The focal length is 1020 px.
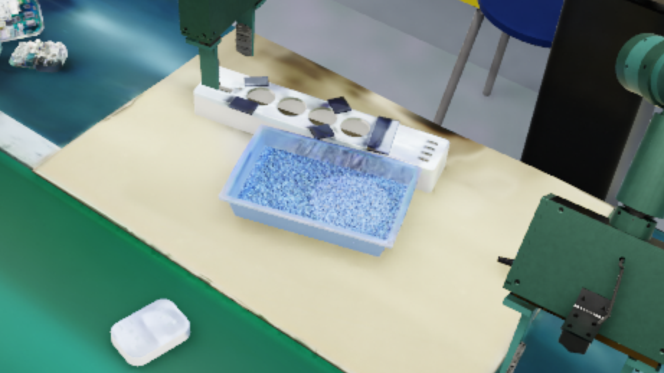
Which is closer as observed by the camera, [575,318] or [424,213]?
[575,318]

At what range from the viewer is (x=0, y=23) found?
58.64 inches

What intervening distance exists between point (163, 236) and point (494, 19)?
1.120 metres

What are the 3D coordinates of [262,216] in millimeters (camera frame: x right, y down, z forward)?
(-86, 38, 1265)

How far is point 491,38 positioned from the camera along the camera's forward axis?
286.4cm

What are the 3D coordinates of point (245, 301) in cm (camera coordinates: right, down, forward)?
(-10.2, 13.6, 119.2)

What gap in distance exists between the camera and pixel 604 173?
1472 mm

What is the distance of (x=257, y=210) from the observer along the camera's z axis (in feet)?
4.125

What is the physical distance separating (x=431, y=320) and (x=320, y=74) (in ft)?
1.531

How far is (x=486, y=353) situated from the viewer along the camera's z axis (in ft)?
3.814

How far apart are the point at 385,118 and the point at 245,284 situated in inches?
12.44

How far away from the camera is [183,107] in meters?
1.430

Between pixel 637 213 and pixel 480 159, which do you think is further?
pixel 480 159

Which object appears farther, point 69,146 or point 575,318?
point 69,146

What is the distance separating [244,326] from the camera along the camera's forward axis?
3.859 ft

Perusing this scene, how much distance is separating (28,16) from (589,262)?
0.984 m

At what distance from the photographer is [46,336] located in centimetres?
114.7
